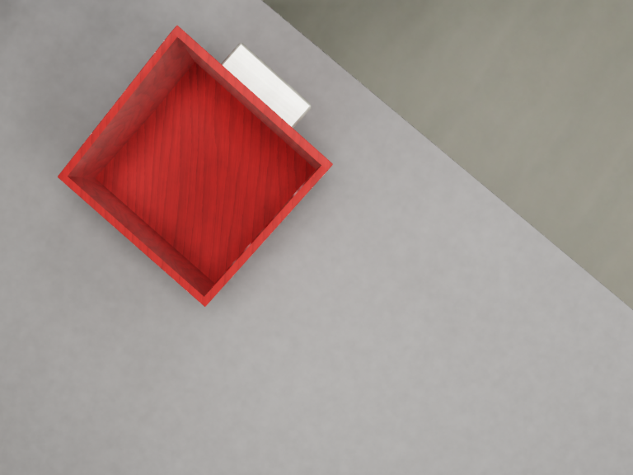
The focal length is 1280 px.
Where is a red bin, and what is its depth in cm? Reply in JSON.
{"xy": [166, 185], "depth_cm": 53.5}
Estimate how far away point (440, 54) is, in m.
1.278
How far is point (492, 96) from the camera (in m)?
1.281
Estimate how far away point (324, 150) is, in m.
0.539
